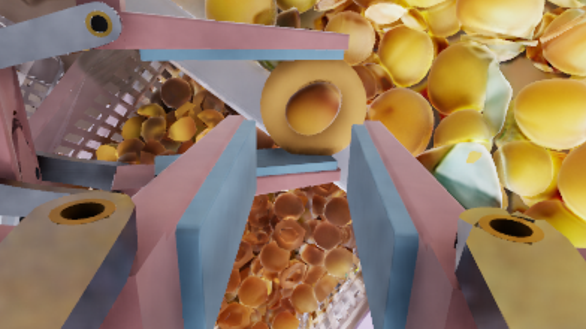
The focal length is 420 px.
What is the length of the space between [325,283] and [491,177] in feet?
0.974

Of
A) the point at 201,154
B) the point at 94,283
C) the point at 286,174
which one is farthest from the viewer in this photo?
the point at 286,174

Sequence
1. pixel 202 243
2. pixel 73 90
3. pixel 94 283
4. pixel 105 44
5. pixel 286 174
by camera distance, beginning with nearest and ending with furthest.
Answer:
1. pixel 94 283
2. pixel 202 243
3. pixel 105 44
4. pixel 286 174
5. pixel 73 90

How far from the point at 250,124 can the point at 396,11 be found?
13.6 centimetres

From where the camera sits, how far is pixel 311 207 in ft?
1.685

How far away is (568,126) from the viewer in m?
0.178

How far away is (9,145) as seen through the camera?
0.114m

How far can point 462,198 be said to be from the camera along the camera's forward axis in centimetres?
20.2

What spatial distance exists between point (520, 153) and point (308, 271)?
334mm

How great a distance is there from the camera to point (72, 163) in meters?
0.140

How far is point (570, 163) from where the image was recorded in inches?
7.16

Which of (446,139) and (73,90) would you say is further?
(73,90)

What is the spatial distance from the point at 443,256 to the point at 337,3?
199 mm

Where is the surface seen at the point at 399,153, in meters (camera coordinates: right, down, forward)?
(0.021, -0.002, 0.081)

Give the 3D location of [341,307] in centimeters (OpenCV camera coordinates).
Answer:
(5.3, 15.4, 44.1)

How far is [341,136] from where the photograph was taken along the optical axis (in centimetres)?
14.6

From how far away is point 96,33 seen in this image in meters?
0.106

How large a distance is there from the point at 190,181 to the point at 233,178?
0.043ft

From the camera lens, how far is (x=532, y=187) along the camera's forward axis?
0.194 meters

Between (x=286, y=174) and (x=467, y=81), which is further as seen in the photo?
(x=467, y=81)

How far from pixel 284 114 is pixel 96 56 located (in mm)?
304

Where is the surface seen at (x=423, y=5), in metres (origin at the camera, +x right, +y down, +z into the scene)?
(0.062, -0.075, 0.204)
